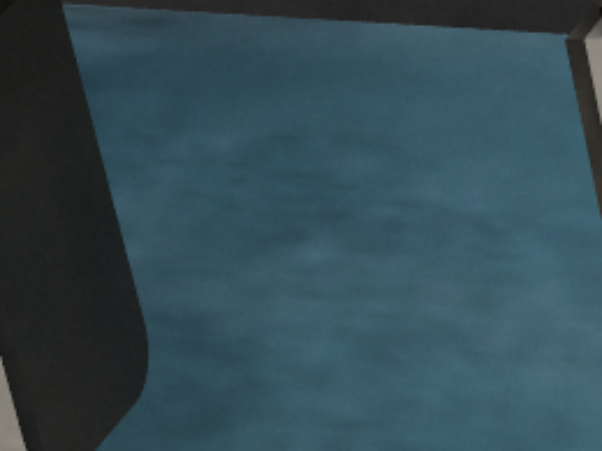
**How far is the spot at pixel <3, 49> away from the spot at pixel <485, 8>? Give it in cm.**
about 27.9 centimeters

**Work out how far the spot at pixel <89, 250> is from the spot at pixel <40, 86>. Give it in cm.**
about 1.5 centimeters

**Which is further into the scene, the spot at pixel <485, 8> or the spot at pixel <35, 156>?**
the spot at pixel <485, 8>

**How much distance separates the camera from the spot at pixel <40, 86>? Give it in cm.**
about 57.1 centimeters

